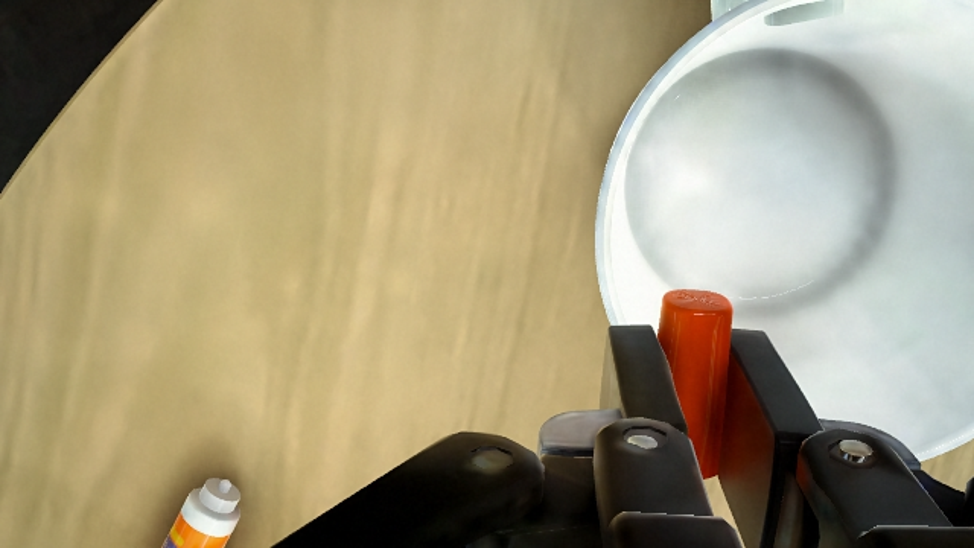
Prompt: How far forward until the jaws are level with the orange marker @ (218, 504), in inches?
Response: 3.7 in.

Prompt: The orange marker @ (218, 504) right of the gripper?
Response: no

